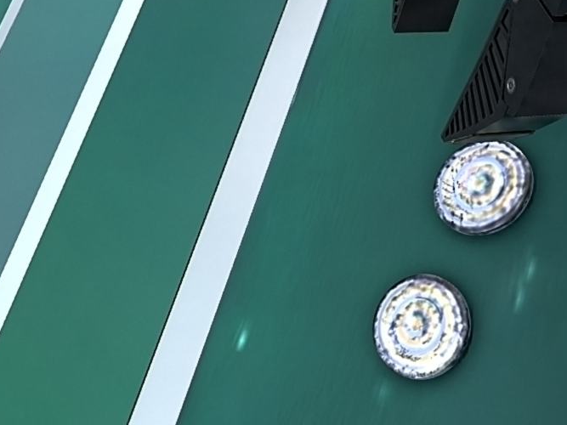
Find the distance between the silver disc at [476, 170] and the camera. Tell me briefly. The silver disc at [476, 170] is at a depth of 0.296m.
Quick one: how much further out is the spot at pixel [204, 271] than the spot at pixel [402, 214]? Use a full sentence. Behind the spot at pixel [402, 214], at a greater camera distance, sits the spot at pixel [204, 271], by 0.075m.
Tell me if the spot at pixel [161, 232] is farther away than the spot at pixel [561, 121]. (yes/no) yes
